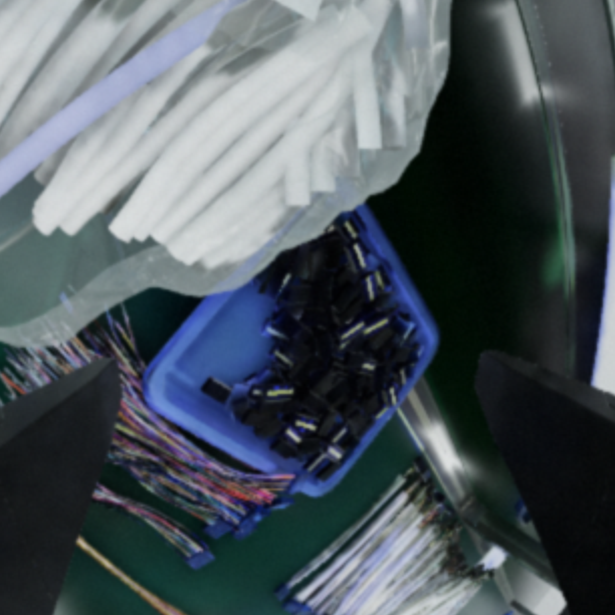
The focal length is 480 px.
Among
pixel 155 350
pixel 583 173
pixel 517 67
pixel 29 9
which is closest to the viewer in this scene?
pixel 29 9

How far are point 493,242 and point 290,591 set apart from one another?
47.4 cm

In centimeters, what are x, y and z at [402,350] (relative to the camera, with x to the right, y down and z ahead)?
(8.0, 3.6, 39.5)

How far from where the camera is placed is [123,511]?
31.3cm

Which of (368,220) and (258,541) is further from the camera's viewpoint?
(258,541)

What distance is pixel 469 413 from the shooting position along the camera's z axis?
0.648 metres

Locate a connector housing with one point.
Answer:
(236, 400)

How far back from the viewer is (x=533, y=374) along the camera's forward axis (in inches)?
3.68

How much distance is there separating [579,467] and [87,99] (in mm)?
184

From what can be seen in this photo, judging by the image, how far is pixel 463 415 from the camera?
63.6 cm

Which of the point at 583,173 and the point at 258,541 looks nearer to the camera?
the point at 258,541

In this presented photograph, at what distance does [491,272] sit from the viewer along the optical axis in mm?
547

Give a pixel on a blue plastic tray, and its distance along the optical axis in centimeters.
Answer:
(171, 382), 29.3 centimeters

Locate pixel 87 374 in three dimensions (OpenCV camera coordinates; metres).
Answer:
(-0.045, 0.014, 0.091)

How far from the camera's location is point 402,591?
661 mm

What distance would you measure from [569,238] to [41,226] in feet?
2.453

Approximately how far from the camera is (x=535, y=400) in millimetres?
89

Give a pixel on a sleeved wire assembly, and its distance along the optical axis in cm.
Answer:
[439,497], 58.2 cm

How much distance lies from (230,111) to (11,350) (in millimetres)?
173

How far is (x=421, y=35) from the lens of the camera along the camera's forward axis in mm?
163

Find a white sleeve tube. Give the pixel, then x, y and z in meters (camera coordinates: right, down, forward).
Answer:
[51,135], at (-0.094, -0.063, 0.152)
